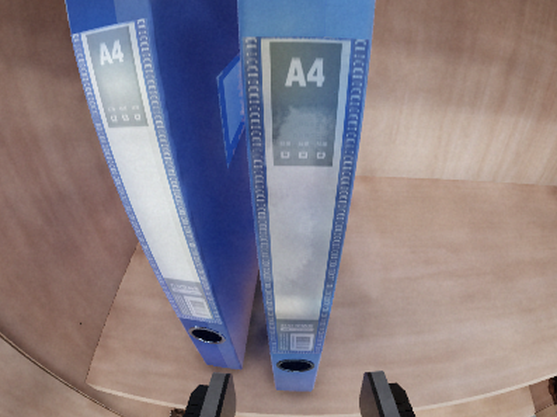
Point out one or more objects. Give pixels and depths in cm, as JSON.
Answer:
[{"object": "blue folder", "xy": [285, 115], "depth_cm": 9.0}]

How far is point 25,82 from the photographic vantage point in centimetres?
18.9

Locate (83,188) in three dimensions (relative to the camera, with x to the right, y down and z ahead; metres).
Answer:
(-0.208, -0.020, 0.292)

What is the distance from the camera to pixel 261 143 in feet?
0.318

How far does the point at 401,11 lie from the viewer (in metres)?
0.345

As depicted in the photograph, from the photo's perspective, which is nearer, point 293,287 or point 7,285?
point 293,287

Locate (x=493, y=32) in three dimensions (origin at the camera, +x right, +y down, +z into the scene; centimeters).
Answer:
(31.5, -25.9, 33.9)

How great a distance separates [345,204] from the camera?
0.366 ft

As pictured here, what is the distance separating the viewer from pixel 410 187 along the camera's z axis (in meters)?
0.504

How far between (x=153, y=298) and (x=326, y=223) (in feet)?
1.007

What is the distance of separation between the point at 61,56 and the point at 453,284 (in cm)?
51.1

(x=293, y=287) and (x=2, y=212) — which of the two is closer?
(x=293, y=287)

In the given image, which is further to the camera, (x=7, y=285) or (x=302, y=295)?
(x=7, y=285)

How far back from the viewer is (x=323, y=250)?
129mm

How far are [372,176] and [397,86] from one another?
167 mm

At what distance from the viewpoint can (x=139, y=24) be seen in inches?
3.49

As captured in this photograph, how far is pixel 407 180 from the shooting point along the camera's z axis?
519 mm

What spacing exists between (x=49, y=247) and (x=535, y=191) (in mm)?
778
